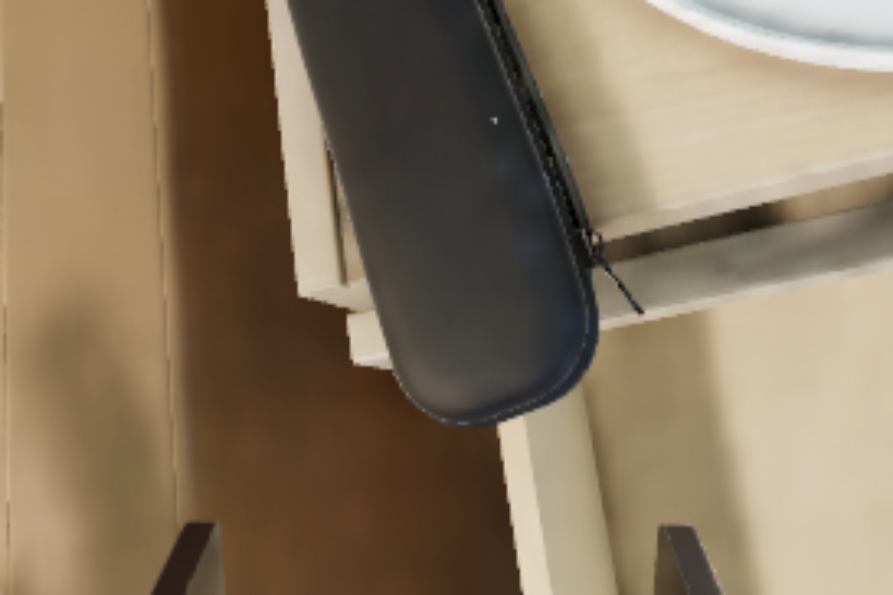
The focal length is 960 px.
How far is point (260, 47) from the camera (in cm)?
49.1
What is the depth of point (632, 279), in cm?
31.2
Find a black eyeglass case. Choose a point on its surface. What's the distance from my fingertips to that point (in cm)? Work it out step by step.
Where the fingertips would meet: pixel (436, 531), depth ≈ 20.6 cm
Black eyeglass case: pixel (433, 145), depth ≈ 26.5 cm
Ahead = object depth − fingertip depth = 26.5 − 20.6 = 5.9 cm
Right of the fingertips ≈ 0.0 cm
Down from the fingertips ≈ -9.2 cm
Straight-line distance = √(ahead² + right² + down²) = √(5.9² + 0.0² + (-9.2)²) = 10.9 cm
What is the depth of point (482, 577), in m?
0.613
